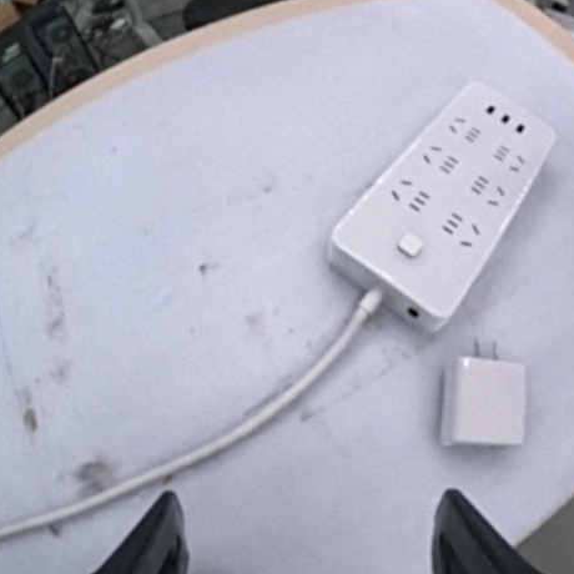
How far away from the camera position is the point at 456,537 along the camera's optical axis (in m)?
0.081

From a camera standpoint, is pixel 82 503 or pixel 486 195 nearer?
pixel 82 503

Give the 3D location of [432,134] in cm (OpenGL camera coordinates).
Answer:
(10.4, 11.3, -26.8)

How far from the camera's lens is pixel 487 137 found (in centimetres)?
26.7

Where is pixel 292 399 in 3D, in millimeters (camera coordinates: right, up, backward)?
(3, -65, -227)

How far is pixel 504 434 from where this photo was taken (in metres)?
0.189

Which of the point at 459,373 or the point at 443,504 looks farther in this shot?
the point at 459,373

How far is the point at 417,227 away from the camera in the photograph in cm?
23.8

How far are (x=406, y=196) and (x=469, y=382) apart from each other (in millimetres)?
121

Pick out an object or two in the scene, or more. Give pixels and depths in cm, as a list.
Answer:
- white wall charger plug [471,382]: 20.2 cm
- white power strip [453,189]: 24.9 cm

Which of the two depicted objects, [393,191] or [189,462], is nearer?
[189,462]

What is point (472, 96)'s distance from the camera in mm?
285

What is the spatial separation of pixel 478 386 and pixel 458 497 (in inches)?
4.88

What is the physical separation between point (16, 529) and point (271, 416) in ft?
0.655

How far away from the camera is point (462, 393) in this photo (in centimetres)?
20.1

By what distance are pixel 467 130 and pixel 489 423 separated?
0.209 meters

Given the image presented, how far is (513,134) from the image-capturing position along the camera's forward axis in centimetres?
26.8

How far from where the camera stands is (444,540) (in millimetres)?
91
